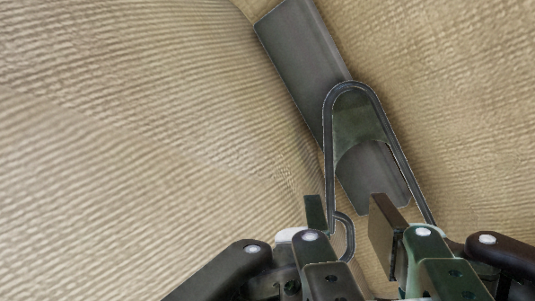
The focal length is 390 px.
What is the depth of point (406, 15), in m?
0.251
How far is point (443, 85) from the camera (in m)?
0.258
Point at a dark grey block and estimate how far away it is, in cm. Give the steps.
Location: (291, 48)
Endpoints: (285, 86), (340, 55)
Span in pixels = sqrt((340 - 285)^2 + (86 - 55)^2) = 63 px
True span: about 5.1 cm
Depth = focal length * true span / span in pixels = 390 * 5.1 / 63 = 31.6 cm
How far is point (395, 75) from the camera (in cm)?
28.0
